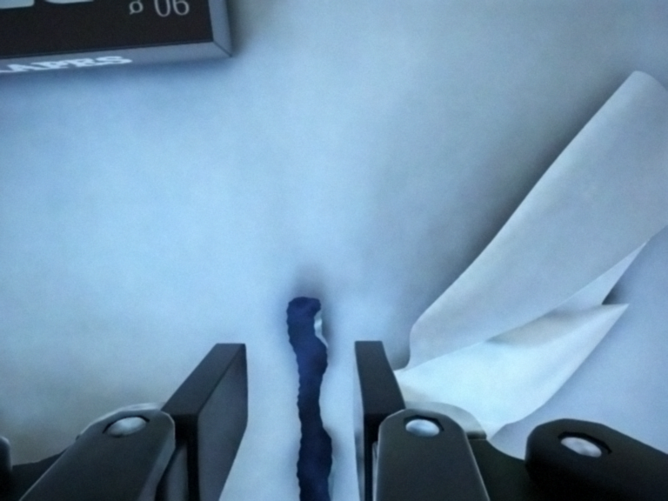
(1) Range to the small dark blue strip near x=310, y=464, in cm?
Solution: around 15.0 cm
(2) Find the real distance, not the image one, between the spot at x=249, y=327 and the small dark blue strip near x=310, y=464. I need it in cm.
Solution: around 5.8 cm
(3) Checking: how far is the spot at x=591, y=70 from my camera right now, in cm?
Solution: around 11.9 cm
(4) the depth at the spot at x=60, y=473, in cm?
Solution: around 4.4 cm
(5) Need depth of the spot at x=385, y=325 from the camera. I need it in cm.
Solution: around 14.2 cm
